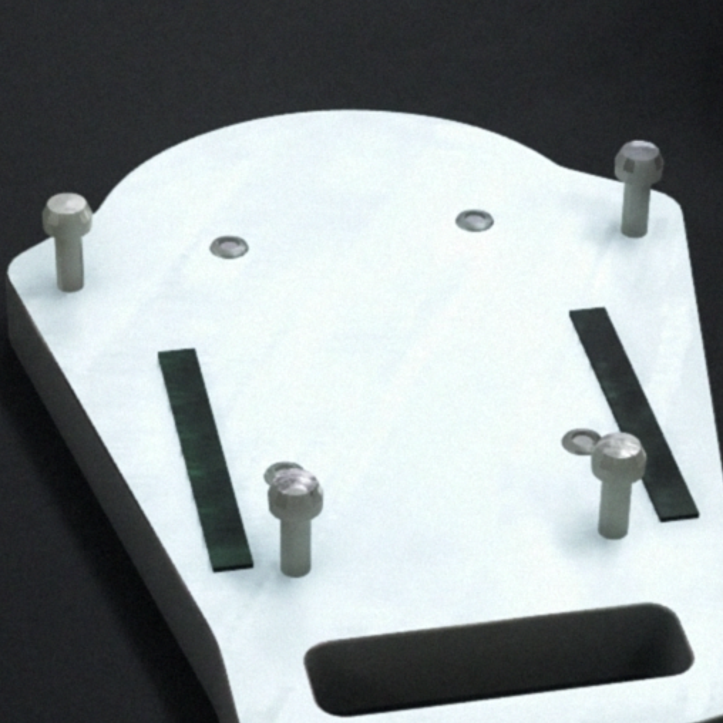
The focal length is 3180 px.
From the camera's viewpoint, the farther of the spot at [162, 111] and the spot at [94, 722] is the spot at [162, 111].
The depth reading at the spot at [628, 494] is 76cm.
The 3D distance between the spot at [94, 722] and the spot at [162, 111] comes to 28cm.
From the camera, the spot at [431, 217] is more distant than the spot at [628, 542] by 12cm.
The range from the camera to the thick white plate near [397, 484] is 79cm.
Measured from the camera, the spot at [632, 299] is 86cm away.
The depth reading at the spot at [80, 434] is 82cm.
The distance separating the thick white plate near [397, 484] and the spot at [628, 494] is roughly 6cm.
